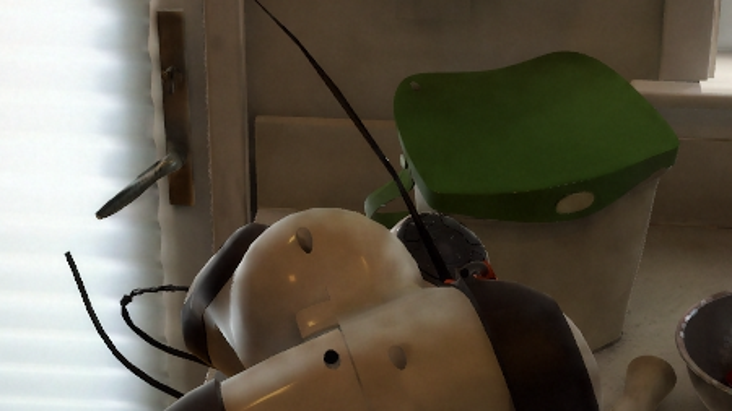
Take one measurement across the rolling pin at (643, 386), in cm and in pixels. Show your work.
Real span ≈ 4.0 cm
Endpoints: (624, 379), (666, 396)
Apparent span = √((666 − 624)² + (396 − 379)²) = 45 px
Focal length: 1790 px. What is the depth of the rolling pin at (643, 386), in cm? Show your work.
Depth = focal length × real span / apparent span = 1790 × 4.0 / 45 = 159.1 cm
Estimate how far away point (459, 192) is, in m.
1.569
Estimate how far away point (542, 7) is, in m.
1.878
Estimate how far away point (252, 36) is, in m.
1.916
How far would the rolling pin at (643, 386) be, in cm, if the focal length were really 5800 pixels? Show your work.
Depth = focal length × real span / apparent span = 5800 × 4.0 / 45 = 515.6 cm
